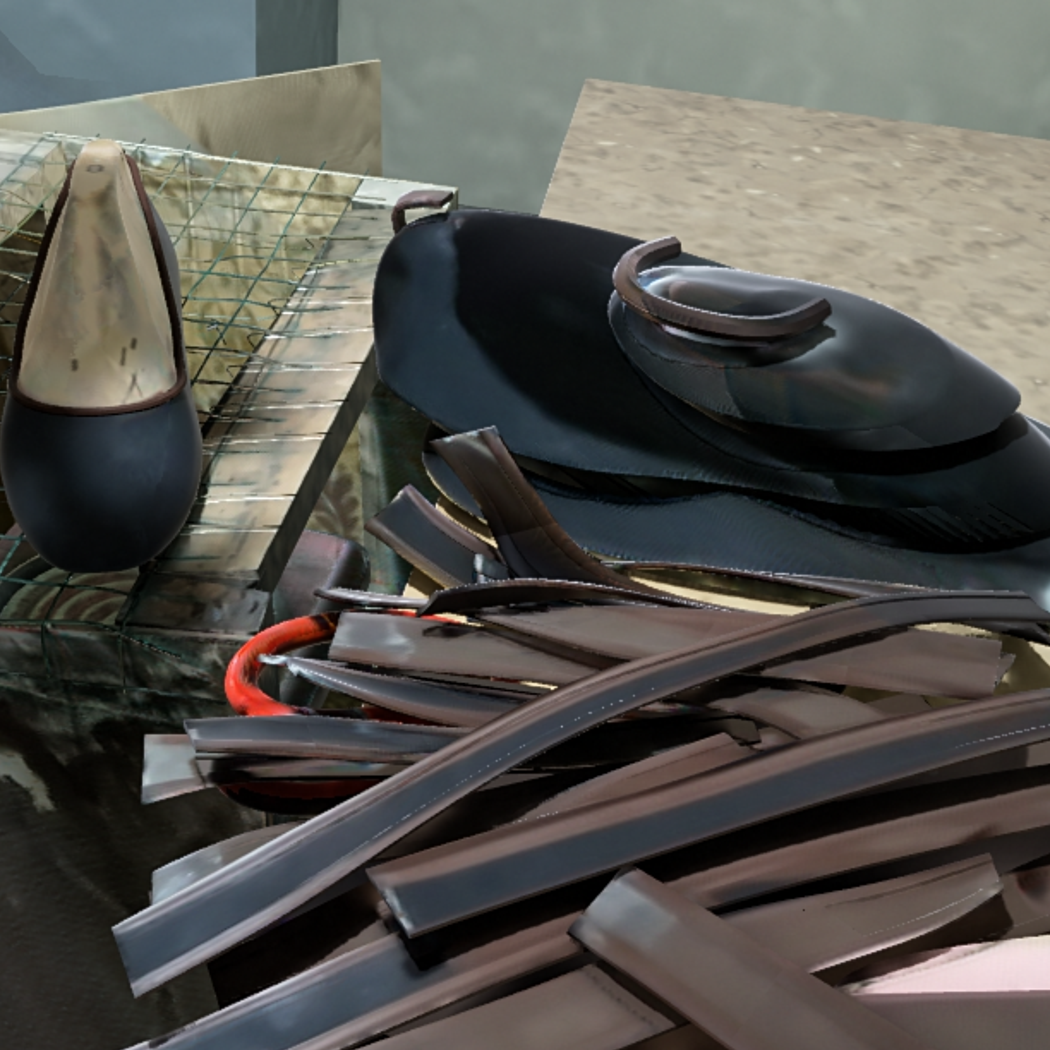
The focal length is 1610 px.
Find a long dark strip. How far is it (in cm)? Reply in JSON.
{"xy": [716, 805], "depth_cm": 41.1}
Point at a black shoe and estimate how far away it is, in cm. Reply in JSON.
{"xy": [119, 380], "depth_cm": 63.7}
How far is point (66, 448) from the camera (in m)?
0.614
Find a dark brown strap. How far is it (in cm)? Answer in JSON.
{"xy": [621, 640], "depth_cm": 45.3}
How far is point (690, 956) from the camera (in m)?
0.377
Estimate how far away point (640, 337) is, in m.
0.548
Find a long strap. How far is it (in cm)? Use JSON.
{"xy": [282, 877], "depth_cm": 38.6}
